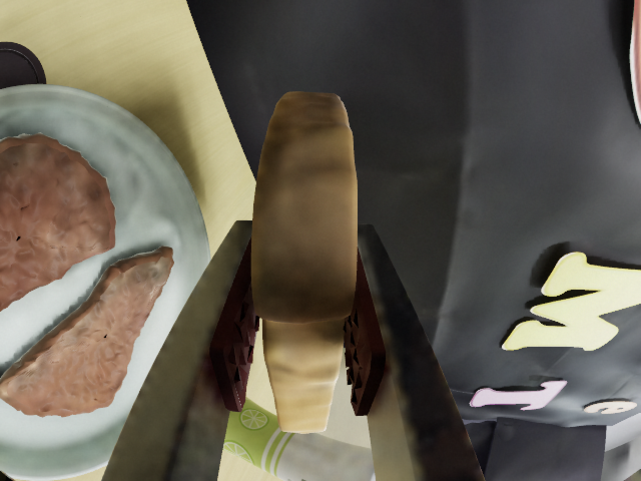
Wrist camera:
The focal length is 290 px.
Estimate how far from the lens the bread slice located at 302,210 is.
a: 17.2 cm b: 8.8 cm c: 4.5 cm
c
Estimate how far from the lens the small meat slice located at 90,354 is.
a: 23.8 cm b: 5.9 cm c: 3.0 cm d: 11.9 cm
d
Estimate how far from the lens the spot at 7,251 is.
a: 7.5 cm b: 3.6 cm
a
